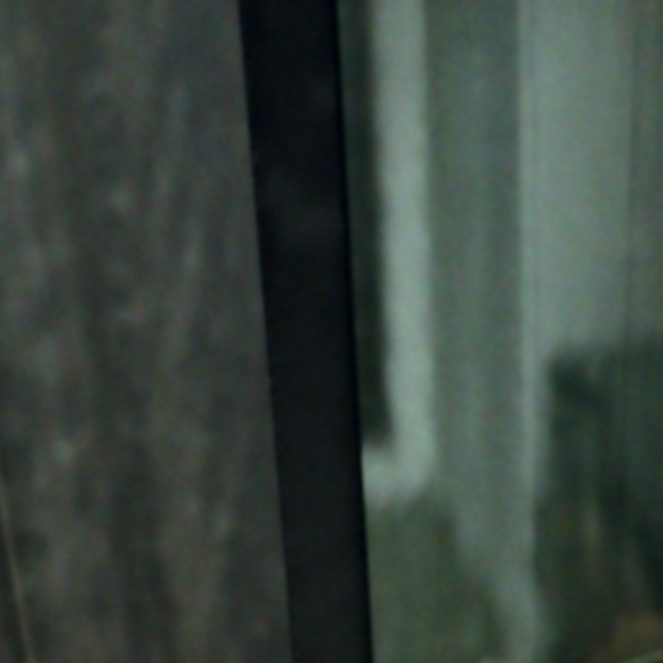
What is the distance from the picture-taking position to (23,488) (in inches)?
29.53

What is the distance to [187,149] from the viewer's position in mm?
652

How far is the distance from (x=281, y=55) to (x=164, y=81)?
0.679 feet

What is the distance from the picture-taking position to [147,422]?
802 mm

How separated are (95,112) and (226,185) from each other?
0.577ft

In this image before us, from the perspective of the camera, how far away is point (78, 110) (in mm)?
656

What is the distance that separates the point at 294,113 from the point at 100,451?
0.493m

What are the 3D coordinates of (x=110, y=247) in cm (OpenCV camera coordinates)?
(-26.4, -11.3, 72.2)

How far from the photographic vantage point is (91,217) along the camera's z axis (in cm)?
69.6

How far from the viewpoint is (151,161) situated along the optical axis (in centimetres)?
66.5

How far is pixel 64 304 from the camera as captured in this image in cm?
68.9

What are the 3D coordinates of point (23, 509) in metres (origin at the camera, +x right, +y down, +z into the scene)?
(-0.351, 0.194, 0.761)

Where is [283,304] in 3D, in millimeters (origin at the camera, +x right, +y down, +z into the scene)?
(-42, -33, 557)

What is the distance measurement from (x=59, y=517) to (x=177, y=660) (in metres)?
0.314

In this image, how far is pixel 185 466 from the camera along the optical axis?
79.6cm

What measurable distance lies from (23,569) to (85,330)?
0.307 meters

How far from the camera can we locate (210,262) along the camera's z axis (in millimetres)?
696
